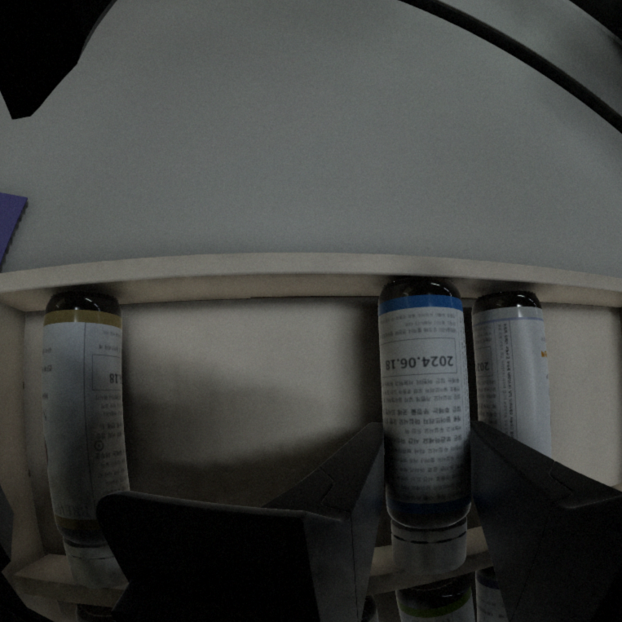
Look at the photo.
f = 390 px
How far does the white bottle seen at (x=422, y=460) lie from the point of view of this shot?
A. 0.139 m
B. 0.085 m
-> B
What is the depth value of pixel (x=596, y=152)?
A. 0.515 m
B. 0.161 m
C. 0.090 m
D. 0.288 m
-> B
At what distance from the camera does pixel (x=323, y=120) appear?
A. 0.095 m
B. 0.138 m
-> B
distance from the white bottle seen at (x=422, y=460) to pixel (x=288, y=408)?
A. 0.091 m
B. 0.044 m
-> B
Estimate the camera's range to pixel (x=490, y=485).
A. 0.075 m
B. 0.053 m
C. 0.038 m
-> A
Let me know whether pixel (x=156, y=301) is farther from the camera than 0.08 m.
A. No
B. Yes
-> B
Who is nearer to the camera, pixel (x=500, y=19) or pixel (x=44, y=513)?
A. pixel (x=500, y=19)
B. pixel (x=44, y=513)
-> B
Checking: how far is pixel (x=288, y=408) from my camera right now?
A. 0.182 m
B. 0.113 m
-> B
